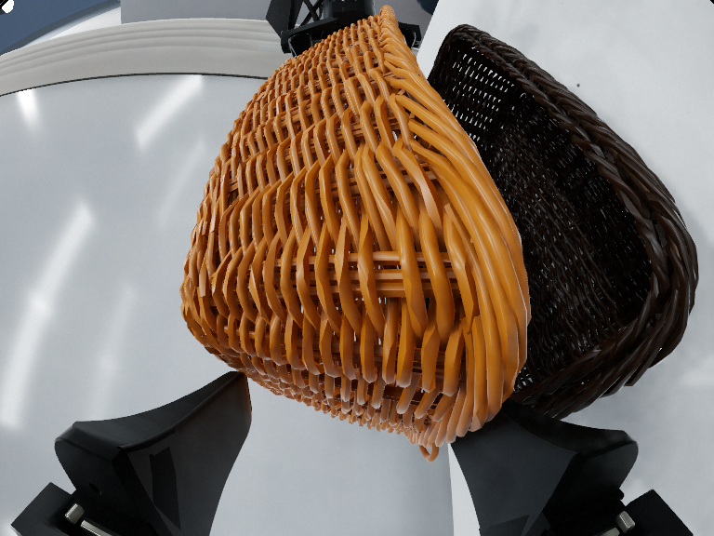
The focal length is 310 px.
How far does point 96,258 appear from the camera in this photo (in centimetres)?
34.5

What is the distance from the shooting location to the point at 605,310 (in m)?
0.14

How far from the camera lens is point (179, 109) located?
1.969 feet

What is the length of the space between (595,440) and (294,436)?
1.056 feet

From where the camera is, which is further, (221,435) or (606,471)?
(221,435)

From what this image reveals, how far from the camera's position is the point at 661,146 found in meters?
0.12

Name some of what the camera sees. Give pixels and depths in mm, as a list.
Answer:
- dark brown basket [666, 251]: 56 mm
- orange-brown basket [278, 193]: 83 mm

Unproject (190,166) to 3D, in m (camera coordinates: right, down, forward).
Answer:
(-0.310, -0.189, 0.496)

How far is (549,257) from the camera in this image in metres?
0.20

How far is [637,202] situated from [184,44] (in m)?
1.04

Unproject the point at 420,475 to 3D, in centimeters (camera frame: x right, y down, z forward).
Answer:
(7.6, 24.5, 30.5)

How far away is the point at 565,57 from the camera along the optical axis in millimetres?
189

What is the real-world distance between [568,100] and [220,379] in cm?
16.9

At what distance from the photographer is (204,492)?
0.06 meters

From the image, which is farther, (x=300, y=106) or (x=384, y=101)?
(x=300, y=106)

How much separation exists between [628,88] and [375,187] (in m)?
0.23

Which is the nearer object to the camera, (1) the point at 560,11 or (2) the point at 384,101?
(2) the point at 384,101

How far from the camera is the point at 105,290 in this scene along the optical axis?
0.33m
